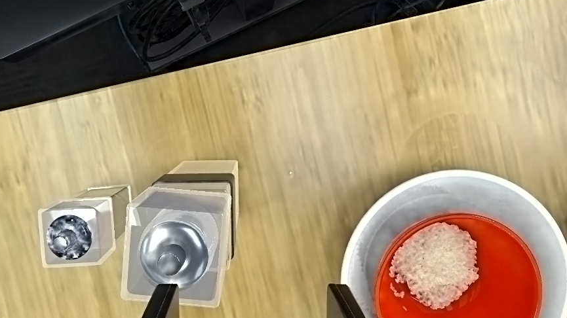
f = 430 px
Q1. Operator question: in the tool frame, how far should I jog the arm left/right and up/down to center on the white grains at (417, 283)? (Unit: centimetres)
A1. right: 12.6 cm, down: 7.0 cm

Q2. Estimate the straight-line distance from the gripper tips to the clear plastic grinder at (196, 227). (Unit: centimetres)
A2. 5.4 cm

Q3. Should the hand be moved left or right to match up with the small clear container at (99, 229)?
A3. left

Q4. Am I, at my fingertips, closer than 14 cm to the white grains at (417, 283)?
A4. no

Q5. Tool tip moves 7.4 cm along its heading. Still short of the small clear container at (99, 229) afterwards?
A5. yes

